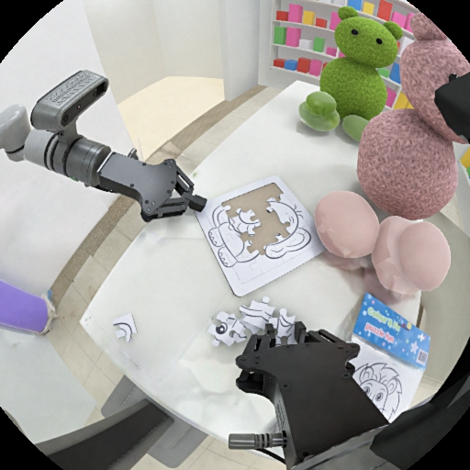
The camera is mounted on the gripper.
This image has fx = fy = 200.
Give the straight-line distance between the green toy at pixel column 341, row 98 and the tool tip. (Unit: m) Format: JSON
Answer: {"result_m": 0.439}
